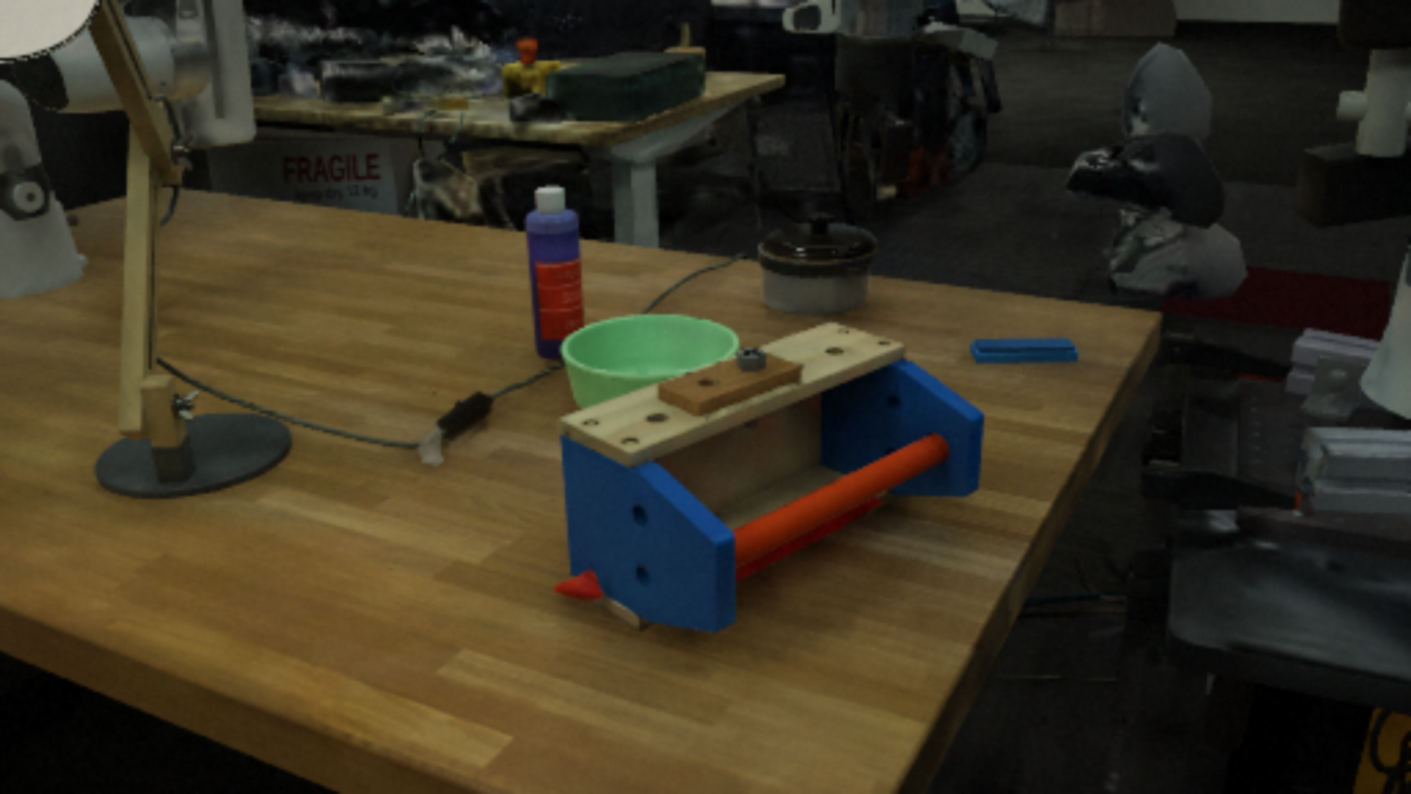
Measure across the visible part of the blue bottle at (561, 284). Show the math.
Actual span ≈ 5.0 cm
Edge pixels: (529, 286), (581, 283)
Span in the image = sqrt((581 - 529)^2 + (286 - 283)^2) = 52 px
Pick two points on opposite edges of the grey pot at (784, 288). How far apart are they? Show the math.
Actual span ≈ 11.4 cm
Edge pixels: (761, 276), (867, 290)
Span in the image = sqrt((867 - 761)^2 + (290 - 276)^2) = 107 px
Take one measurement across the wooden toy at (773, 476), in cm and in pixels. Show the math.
Actual span ≈ 28.4 cm
Edge pixels: (568, 549), (974, 405)
Span in the image = sqrt((974 - 568)^2 + (549 - 405)^2) = 431 px
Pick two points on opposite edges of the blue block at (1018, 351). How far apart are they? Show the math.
Actual span ≈ 10.0 cm
Edge pixels: (970, 351), (1077, 351)
Span in the image = 1077 - 970 = 107 px
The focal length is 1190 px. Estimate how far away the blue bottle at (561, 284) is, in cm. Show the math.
Depth = focal length * actual span / span in the image = 1190 * 5.0 / 52 = 114.4 cm
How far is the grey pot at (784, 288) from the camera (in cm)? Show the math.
Depth = focal length * actual span / span in the image = 1190 * 11.4 / 107 = 126.8 cm
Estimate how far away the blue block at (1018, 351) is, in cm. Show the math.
Depth = focal length * actual span / span in the image = 1190 * 10.0 / 107 = 111.2 cm
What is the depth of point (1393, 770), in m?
1.690
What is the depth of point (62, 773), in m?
1.759
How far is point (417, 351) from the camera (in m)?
1.188
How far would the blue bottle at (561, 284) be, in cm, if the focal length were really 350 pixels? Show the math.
Depth = focal length * actual span / span in the image = 350 * 5.0 / 52 = 33.7 cm
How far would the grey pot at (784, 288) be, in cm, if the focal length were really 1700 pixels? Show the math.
Depth = focal length * actual span / span in the image = 1700 * 11.4 / 107 = 181.1 cm
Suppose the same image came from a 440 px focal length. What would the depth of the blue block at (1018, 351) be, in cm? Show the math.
Depth = focal length * actual span / span in the image = 440 * 10.0 / 107 = 41.1 cm
